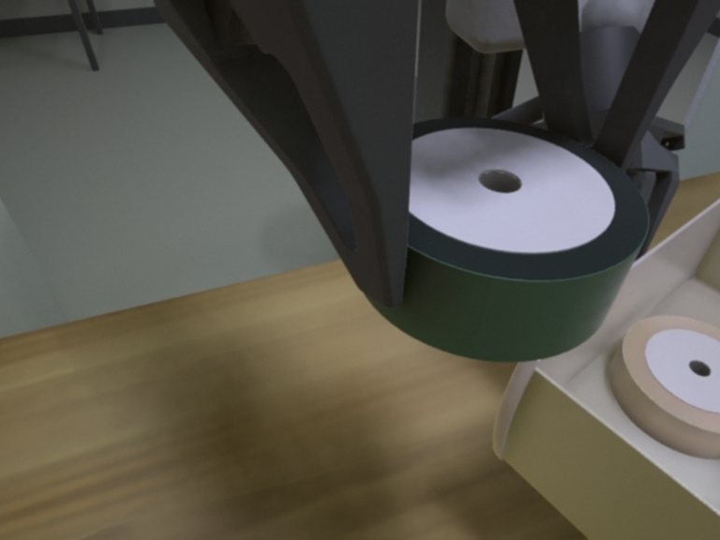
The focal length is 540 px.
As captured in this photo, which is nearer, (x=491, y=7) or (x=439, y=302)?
(x=439, y=302)

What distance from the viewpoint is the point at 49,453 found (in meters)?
0.380

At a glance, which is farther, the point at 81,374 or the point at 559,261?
the point at 81,374

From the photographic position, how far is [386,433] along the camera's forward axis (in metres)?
0.385

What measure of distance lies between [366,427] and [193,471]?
120 millimetres

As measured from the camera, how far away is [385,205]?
0.320ft

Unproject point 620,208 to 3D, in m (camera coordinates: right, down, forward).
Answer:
(0.062, -0.015, 0.127)

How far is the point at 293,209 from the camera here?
6.047ft

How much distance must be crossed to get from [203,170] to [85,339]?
65.72 inches

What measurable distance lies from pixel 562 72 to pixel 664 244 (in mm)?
161

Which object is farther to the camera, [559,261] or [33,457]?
[33,457]

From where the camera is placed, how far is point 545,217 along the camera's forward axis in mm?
122

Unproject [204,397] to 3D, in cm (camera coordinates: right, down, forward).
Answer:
(-11.6, 9.5, 41.1)

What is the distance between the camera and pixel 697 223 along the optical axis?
294 mm

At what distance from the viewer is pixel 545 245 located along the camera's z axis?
0.115 meters

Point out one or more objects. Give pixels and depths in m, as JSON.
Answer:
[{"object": "short beige cylinder", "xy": [690, 396], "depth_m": 0.266}]

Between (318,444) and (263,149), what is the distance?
6.185ft

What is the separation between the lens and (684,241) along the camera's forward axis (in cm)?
29.6
